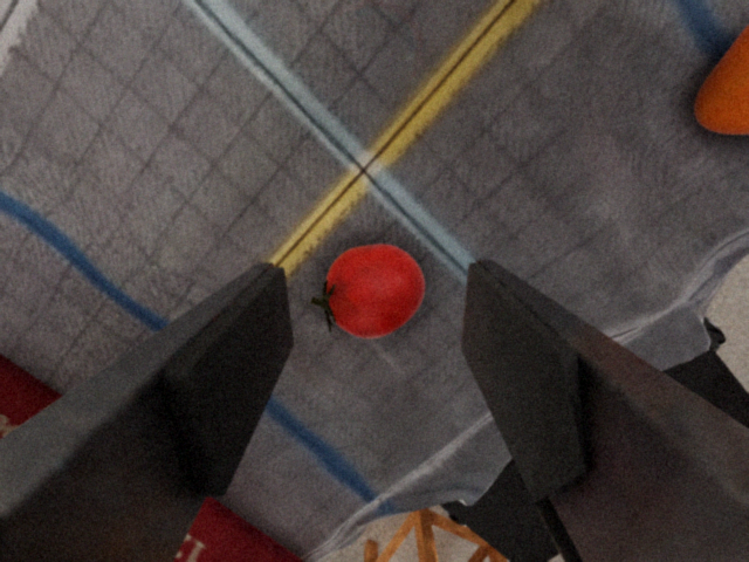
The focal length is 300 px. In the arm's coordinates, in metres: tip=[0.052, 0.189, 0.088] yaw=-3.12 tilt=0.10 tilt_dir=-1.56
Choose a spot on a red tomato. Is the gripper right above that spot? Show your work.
Red tomato: at (386, 279)
Spot straight below the gripper: (375, 298)
Gap right in the image ≈ 0.004 m
Gap up in the image ≈ 0.006 m
Image right, in the arm's axes = (cos(yaw), sin(yaw)) = (cos(-3.12), sin(-3.12)) = (-1.000, -0.022)
Image up, in the arm's axes = (-sin(yaw), cos(yaw)) = (0.022, -1.000)
Move = gap right × image right + gap up × image up = 0.004 × (-1.000, -0.022) + 0.006 × (0.022, -1.000) = (-0.004, -0.006) m
Target = tip + move = (0.052, 0.189) + (-0.004, -0.006) = (0.048, 0.183) m
Distance to move = √((-0.004)² + (-0.006)²) = 0.007 m
Lined up (within 0.02 m)? 0.007 < 0.02, so yes
